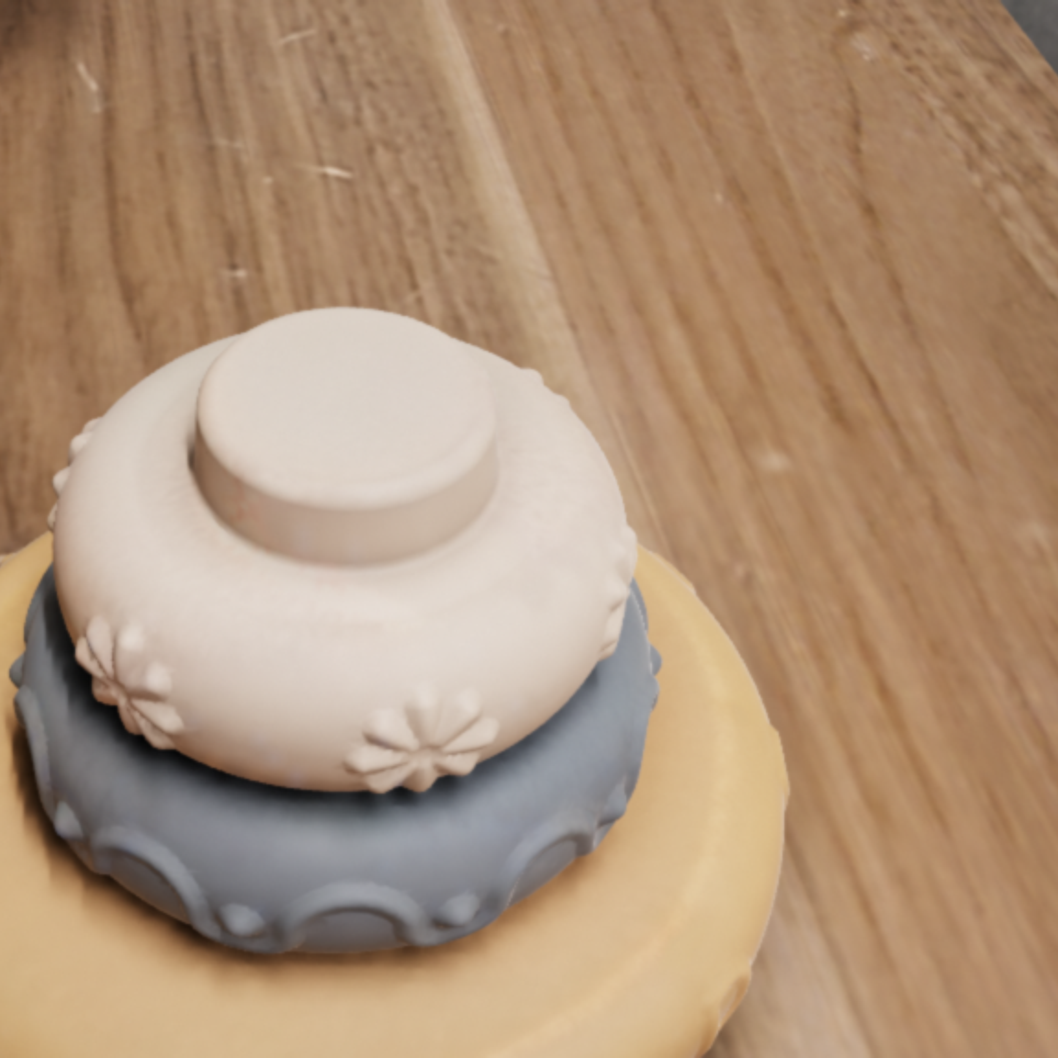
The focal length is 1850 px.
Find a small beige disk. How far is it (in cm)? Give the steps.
Location: (384, 529)
Opposite edges: (77, 660), (604, 456)
Span in pixels = √((604 - 77)² + (660 - 456)²) = 565 px
True span ≈ 5.0 cm
Distance = focal length · true span / span in pixels = 1850 · 5.0 / 565 = 16.4 cm
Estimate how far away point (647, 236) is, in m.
0.288
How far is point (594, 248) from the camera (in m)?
0.284
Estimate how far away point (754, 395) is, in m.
0.264
